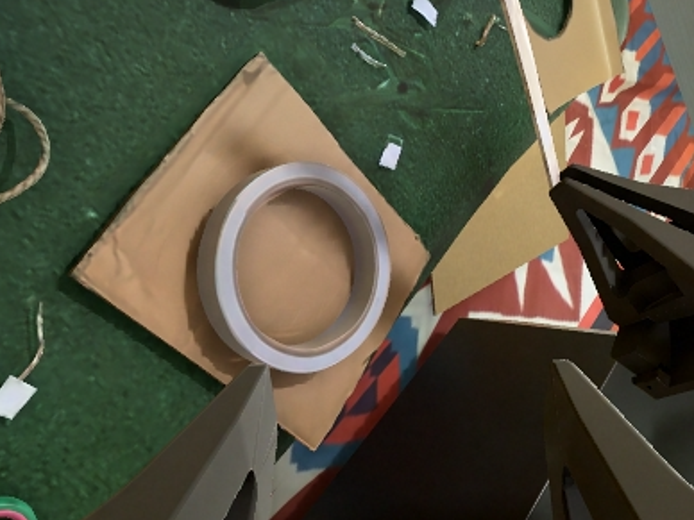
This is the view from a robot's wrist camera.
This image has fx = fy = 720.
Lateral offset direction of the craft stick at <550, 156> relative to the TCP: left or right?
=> With the gripper as reference, the craft stick at <550, 156> sits to the right.
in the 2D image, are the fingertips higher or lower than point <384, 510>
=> The fingertips are higher in the 2D image.
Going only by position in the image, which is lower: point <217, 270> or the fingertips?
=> The fingertips are lower in the image.
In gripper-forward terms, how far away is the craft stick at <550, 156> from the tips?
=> Depth-wise, along the approach, the craft stick at <550, 156> lies in front of the fingers by 21.2 cm.
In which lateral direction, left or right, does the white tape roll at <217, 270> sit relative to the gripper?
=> Measured against the claw, the white tape roll at <217, 270> lies left.
